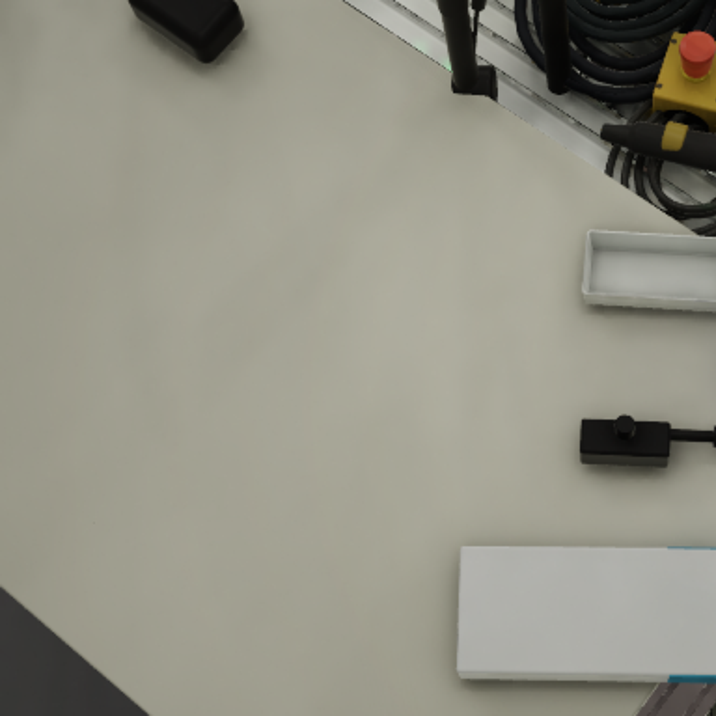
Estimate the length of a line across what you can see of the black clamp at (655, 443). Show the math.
True span: about 3.9 cm
Edges: (654, 467), (657, 421)
Span in the image = sqrt((657 - 654)^2 + (467 - 421)^2) = 46 px
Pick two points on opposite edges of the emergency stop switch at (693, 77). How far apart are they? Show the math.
True span: about 7.7 cm
Edges: (682, 113), (708, 35)
Span in the image = sqrt((708 - 682)^2 + (113 - 35)^2) = 82 px
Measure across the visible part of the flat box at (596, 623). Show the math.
True span: about 10.2 cm
Edges: (596, 548), (596, 680)
Span in the image = 680 - 548 = 132 px
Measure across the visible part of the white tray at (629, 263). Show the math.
True span: about 6.4 cm
Edges: (656, 307), (661, 235)
Span in the image = sqrt((661 - 656)^2 + (307 - 235)^2) = 72 px
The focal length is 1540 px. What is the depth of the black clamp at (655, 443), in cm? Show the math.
Distance = focal length * true span / span in the image = 1540 * 3.9 / 46 = 130.6 cm
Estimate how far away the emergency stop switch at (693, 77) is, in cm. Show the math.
Distance = focal length * true span / span in the image = 1540 * 7.7 / 82 = 144.6 cm
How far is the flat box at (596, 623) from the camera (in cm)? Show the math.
Distance = focal length * true span / span in the image = 1540 * 10.2 / 132 = 119.0 cm
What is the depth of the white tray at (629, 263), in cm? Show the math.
Distance = focal length * true span / span in the image = 1540 * 6.4 / 72 = 136.9 cm
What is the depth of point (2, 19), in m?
1.468
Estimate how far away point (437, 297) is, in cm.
133.2
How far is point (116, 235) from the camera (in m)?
1.377
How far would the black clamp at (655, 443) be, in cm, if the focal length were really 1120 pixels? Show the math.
Distance = focal length * true span / span in the image = 1120 * 3.9 / 46 = 95.0 cm
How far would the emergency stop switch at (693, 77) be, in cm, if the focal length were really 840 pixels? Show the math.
Distance = focal length * true span / span in the image = 840 * 7.7 / 82 = 78.9 cm
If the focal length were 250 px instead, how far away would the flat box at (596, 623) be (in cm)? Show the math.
Distance = focal length * true span / span in the image = 250 * 10.2 / 132 = 19.3 cm
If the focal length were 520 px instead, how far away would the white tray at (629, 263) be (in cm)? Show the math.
Distance = focal length * true span / span in the image = 520 * 6.4 / 72 = 46.2 cm
